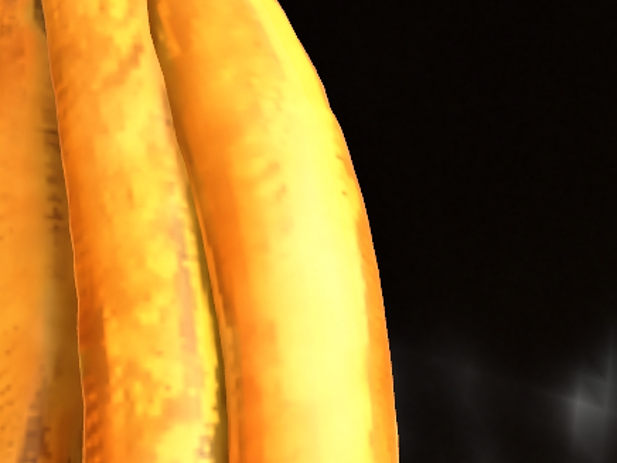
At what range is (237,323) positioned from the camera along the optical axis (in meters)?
0.19

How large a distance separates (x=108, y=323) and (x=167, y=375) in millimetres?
16

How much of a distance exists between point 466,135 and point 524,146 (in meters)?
0.02

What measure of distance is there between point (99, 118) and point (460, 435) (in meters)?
0.12

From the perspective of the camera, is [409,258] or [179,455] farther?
[409,258]

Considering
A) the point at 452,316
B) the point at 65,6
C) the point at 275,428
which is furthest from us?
the point at 452,316

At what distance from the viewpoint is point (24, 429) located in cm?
21.7

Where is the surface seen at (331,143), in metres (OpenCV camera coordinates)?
(0.005, -0.018, 0.197)

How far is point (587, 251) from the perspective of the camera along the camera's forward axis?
0.26 metres

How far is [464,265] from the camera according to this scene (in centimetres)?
25.9

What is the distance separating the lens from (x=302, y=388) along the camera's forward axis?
0.18m

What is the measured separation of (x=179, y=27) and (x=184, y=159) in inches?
1.09

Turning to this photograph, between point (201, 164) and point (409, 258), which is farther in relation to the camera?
point (409, 258)

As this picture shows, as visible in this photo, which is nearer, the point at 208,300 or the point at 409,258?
the point at 208,300

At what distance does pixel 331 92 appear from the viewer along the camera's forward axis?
10.70 inches

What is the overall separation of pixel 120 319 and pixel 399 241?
0.10 metres

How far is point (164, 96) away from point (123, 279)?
0.04m

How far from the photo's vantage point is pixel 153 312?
0.19m

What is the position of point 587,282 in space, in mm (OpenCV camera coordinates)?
(75, 14, 257)

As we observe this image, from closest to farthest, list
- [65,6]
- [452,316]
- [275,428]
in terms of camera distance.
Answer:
[275,428] → [65,6] → [452,316]

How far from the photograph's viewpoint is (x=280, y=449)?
0.18 meters

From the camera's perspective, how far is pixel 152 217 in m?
0.20

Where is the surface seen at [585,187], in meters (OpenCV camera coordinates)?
(0.076, -0.012, 0.264)
